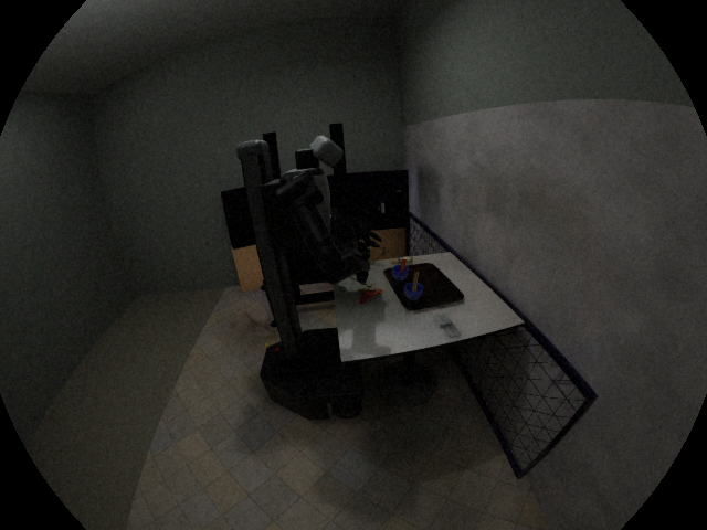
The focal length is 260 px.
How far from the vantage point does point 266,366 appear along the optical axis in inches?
56.32

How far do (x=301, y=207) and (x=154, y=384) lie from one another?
1.999 meters

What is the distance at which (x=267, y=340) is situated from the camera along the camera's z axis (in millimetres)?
2058

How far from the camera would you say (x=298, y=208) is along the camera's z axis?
0.789 m

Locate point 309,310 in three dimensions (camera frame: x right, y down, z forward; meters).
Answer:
(-0.418, 0.439, 2.433)

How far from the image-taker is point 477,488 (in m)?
0.841

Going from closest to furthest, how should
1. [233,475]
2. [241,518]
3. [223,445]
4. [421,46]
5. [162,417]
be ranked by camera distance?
[241,518], [233,475], [223,445], [162,417], [421,46]

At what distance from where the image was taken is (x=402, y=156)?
258.1 cm

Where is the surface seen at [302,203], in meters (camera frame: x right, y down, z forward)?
(-0.161, -0.192, 0.786)

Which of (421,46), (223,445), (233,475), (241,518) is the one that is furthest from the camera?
(421,46)

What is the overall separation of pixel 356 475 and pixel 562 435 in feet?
3.241

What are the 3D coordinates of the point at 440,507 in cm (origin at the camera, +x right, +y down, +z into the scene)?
(41.2, 115.1, 79.6)

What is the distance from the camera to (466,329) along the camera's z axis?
0.956 m

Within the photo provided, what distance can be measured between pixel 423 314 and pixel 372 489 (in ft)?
3.056

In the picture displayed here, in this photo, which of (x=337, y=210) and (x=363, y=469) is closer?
(x=363, y=469)

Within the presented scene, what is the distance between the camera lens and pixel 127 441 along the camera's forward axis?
99.5cm

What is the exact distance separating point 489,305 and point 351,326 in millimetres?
644

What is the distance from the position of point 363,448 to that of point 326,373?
0.486 metres

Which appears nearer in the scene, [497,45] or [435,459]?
[497,45]

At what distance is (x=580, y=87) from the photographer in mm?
461

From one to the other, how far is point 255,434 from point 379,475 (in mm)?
759

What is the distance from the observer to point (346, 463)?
109.1 cm
